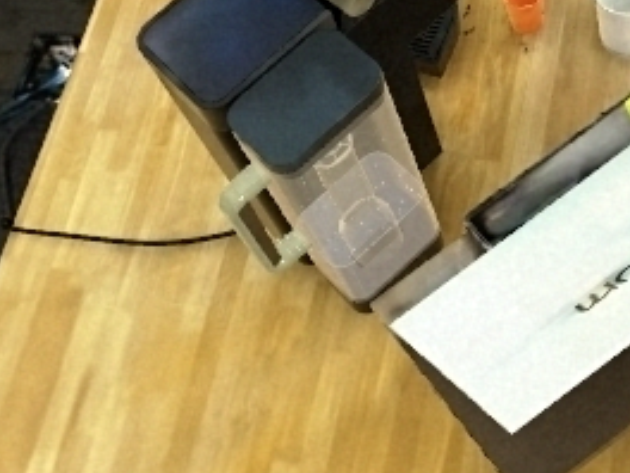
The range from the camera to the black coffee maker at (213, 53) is nine hundred thirty-four millimetres.
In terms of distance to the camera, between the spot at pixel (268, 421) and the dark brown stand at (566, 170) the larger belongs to the spot at pixel (268, 421).
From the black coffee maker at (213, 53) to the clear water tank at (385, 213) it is two hundred ten millimetres.
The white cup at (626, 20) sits one thousand one hundred twenty-one millimetres from the camera.
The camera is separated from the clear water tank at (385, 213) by one thousand seventeen millimetres.
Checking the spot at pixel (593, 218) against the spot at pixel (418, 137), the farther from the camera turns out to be the spot at pixel (418, 137).
